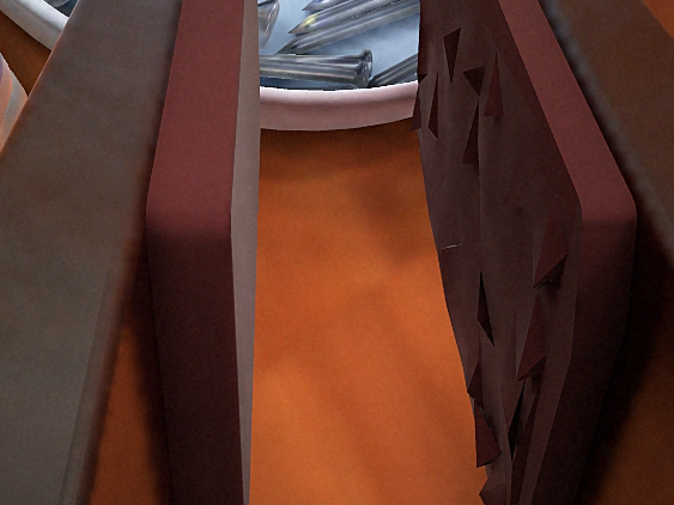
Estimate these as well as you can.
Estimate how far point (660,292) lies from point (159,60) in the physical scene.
approximately 2.3 cm
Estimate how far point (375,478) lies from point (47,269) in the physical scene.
approximately 8.9 cm
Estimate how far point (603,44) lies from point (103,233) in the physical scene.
approximately 2.4 cm
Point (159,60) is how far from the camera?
approximately 4.4 cm
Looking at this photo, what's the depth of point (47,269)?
approximately 3.2 cm
